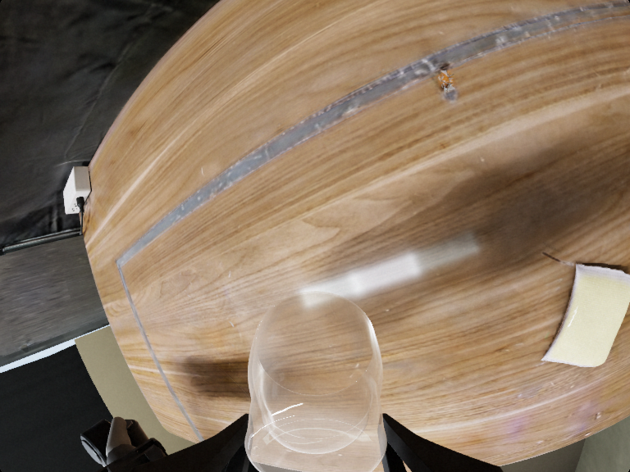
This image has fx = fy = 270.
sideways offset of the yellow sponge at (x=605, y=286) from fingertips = Right 10.0 in
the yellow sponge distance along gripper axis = 1.0 in
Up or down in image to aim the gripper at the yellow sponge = Up
